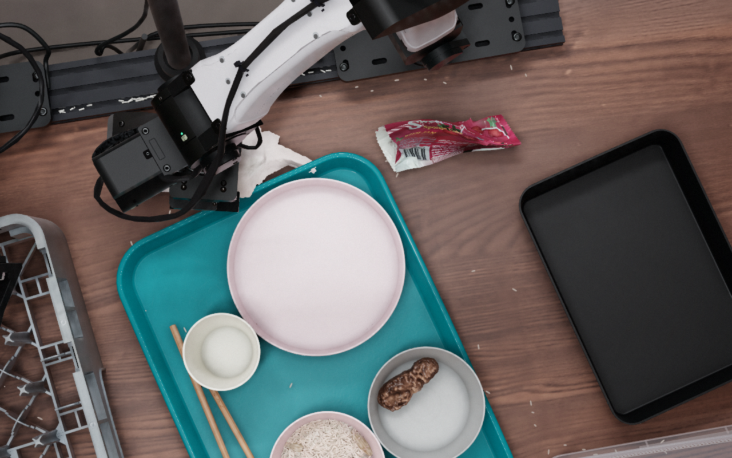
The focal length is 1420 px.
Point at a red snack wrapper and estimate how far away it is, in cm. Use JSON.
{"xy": [438, 143], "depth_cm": 149.6}
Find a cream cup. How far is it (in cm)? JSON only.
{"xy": [237, 350], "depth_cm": 147.4}
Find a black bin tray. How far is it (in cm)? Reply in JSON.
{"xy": [598, 226], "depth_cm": 150.2}
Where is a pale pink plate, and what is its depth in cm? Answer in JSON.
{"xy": [351, 271], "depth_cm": 148.5}
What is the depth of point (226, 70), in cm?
114.9
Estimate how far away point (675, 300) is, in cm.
149.8
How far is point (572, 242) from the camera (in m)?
1.500
